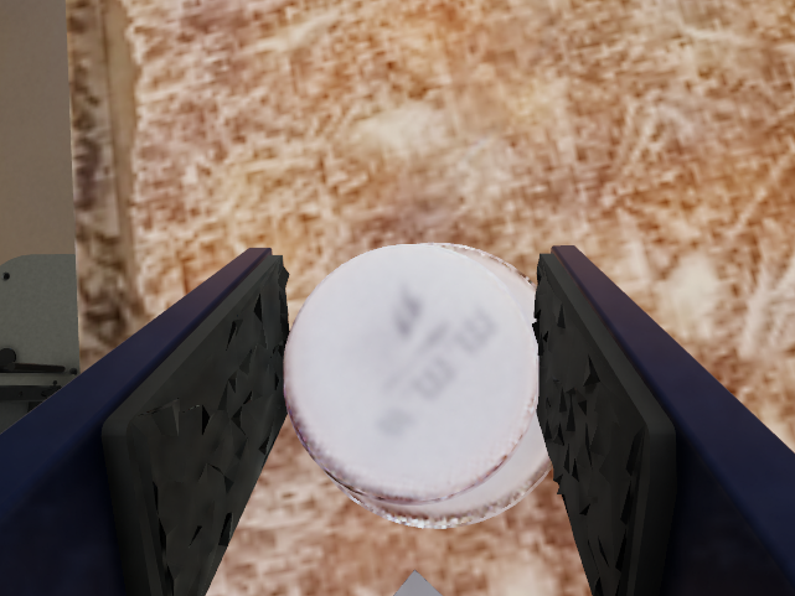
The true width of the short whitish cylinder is 0.038 meters.
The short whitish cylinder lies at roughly 0.091 meters from the camera.
